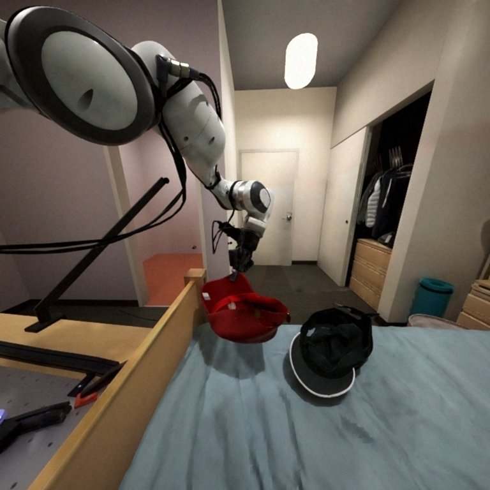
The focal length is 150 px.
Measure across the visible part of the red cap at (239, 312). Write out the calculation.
Actual span ≈ 15.5 cm
Opposite edges: (221, 338), (254, 292)
Span in pixels = √((254 - 221)² + (338 - 292)²) = 57 px
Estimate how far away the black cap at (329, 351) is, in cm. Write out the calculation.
Actual span ≈ 24.6 cm
Opposite edges: (319, 396), (341, 305)
Span in pixels = √((341 - 319)² + (396 - 305)²) = 94 px
Depth = focal length × actual span / span in pixels = 150 × 24.6 / 94 = 39.3 cm
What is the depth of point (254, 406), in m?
0.34
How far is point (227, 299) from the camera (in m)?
0.50
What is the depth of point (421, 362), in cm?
41.6
